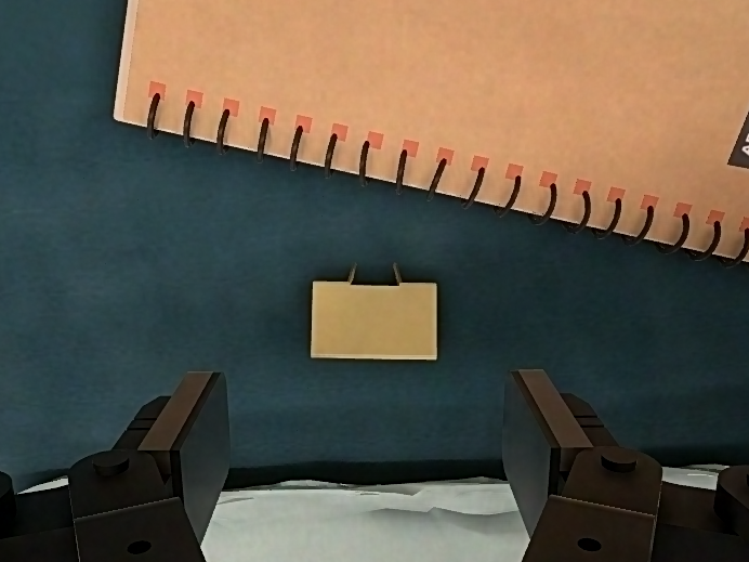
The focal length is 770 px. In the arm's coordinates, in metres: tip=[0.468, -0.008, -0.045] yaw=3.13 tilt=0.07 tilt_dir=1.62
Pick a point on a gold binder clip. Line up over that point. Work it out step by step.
Gold binder clip: at (389, 329)
Spot straight below the gripper: (365, 334)
Error right in the picture ≈ 0.006 m
Error up in the picture ≈ 0.001 m
Picture right, in the arm's axes = (cos(yaw), sin(yaw)) = (cos(3.13), sin(3.13)) = (-1.000, 0.012)
Picture up, in the arm's axes = (-sin(yaw), cos(yaw)) = (-0.012, -1.000)
Move = error right × picture right + error up × picture up = 0.006 × (-1.000, 0.012) + 0.001 × (-0.012, -1.000) = (-0.006, -0.001) m
Target = tip + move = (0.468, -0.008) + (-0.006, -0.001) = (0.462, -0.009) m
Length of the move = √((-0.006)² + (-0.001)²) = 0.006 m
Lined up before the move (within 0.02 m)? 0.006 < 0.02, so yes
